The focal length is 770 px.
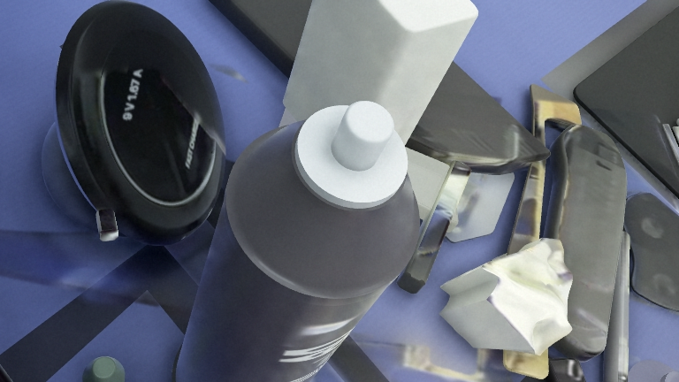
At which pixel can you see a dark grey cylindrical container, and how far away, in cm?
(297, 270), 19.3 cm

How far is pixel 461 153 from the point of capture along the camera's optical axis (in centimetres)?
41.8

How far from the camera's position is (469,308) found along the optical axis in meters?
0.366

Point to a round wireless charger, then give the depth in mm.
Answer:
(152, 142), 335 mm

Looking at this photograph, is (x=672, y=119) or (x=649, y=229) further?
(x=672, y=119)

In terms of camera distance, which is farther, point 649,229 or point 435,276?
point 649,229

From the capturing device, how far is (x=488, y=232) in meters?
0.415

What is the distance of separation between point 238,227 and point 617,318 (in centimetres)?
27.1

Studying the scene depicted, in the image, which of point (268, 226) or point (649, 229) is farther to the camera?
point (649, 229)

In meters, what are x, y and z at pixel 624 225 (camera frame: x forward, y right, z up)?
(0.442, 0.164, -0.020)

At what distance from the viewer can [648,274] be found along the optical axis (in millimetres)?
429

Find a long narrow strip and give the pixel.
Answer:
(532, 194)

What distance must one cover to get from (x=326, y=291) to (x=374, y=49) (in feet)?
0.467

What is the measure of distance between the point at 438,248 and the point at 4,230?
8.08 inches

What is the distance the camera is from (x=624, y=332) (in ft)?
1.301

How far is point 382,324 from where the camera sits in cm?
37.4

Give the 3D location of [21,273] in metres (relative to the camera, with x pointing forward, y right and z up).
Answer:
(0.340, -0.141, -0.037)

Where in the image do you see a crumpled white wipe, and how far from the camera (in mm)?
(527,316), 358 mm

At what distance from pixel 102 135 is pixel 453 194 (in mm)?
185

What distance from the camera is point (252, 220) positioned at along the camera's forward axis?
0.639 ft

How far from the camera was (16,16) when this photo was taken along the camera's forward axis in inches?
16.00
